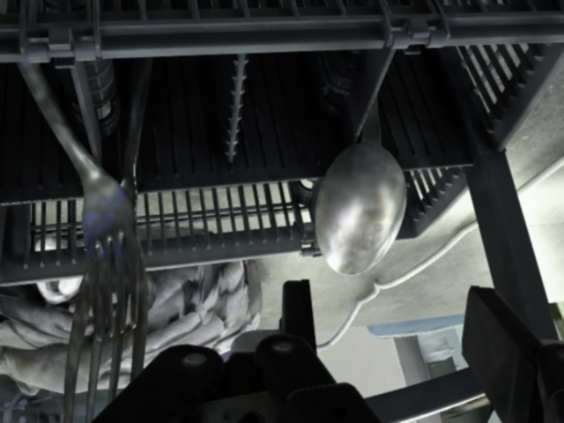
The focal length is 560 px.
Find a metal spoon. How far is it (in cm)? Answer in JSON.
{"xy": [359, 185], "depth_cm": 21.8}
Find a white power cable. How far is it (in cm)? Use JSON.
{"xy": [395, 281], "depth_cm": 66.9}
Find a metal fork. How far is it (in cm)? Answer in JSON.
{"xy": [100, 197], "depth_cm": 20.4}
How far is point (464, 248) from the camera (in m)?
0.701
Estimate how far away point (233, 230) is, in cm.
28.8
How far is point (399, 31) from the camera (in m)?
0.165
